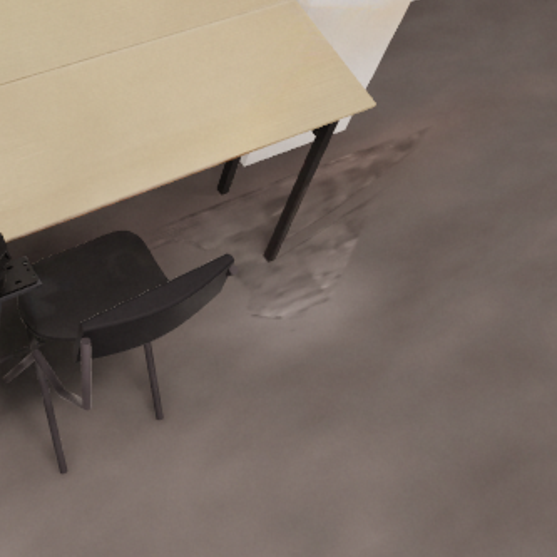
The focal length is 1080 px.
> From the camera's point of view, which is nearer: the spot at (56, 321) or the chair at (131, 305)?
the chair at (131, 305)
> How far does the camera sit from the spot at (141, 285)?
9.1 feet
> what is distance of the spot at (194, 285) to the camera
7.8 feet
> For this image, determine the depth of the spot at (89, 390).
7.7 feet
> Range to the spot at (74, 333)?
8.7 feet
> Any idea how far the chair at (131, 305) is from the spot at (194, 285)?
0.5 feet
> Could you check if the spot at (154, 325) is closer to the camera than 3 feet?
no
> How much distance lies between the spot at (74, 333) and the spot at (154, 325), point to point?
1.2 feet
